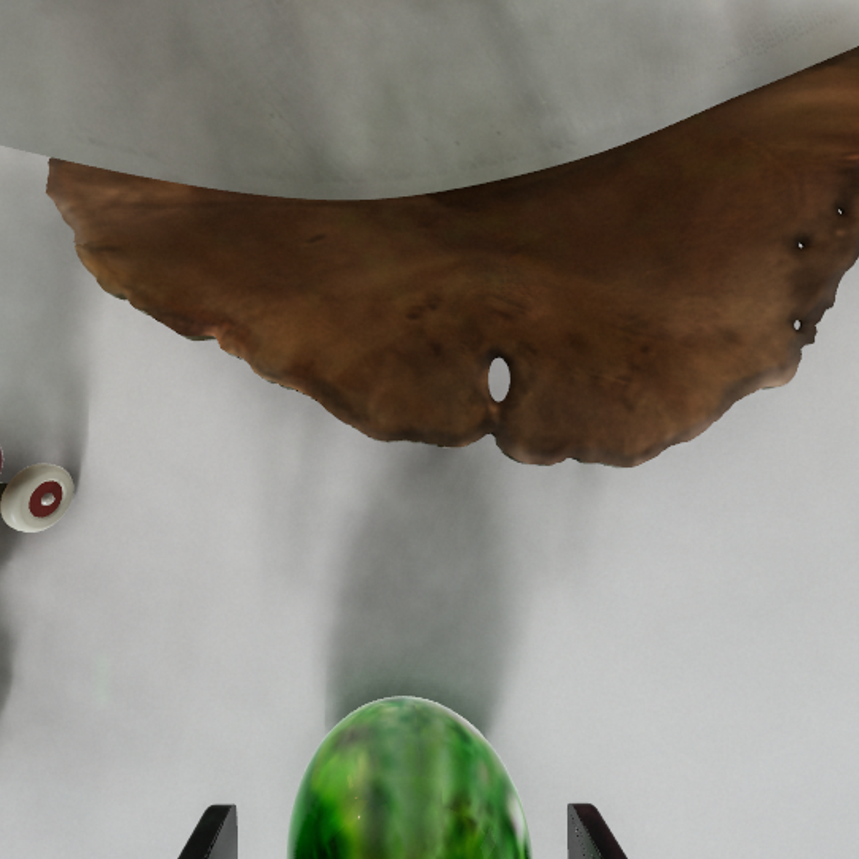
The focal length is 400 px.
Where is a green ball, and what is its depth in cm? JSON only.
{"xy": [393, 785], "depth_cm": 9.3}
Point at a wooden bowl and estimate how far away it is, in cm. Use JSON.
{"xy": [637, 244], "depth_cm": 10.1}
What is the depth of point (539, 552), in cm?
13.7
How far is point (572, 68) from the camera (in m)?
0.122
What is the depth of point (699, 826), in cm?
13.4
